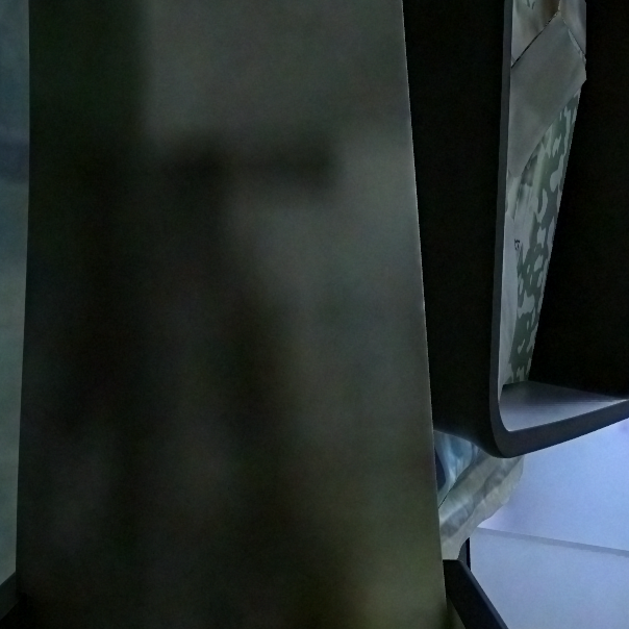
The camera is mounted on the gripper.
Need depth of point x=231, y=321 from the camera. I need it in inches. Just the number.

5.0

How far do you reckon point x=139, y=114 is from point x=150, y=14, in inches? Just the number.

0.6

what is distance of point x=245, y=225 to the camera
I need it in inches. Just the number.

5.0

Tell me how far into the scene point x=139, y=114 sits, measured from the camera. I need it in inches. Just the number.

5.2

